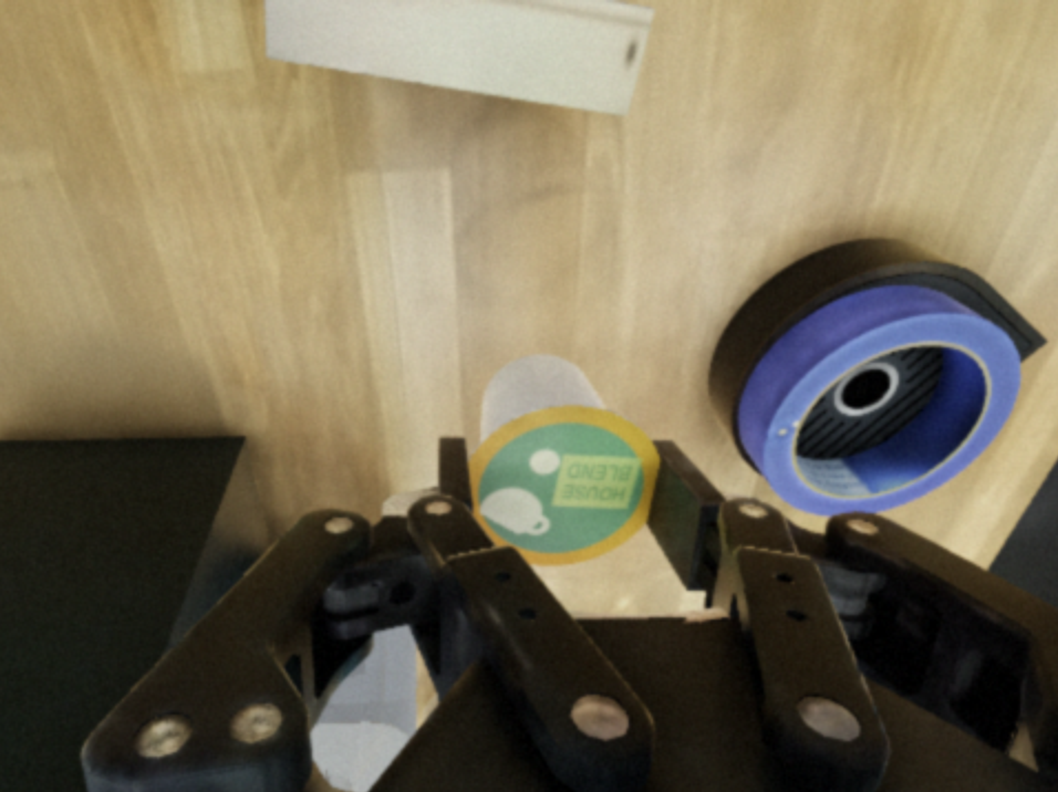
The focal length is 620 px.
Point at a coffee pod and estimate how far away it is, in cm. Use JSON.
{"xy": [592, 474], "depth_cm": 15.4}
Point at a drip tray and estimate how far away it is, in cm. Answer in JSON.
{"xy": [800, 290], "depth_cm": 25.6}
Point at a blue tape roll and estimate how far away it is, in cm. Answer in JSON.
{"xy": [890, 324], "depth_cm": 22.8}
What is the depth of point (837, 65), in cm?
23.0
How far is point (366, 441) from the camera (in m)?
0.312
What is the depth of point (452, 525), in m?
0.113
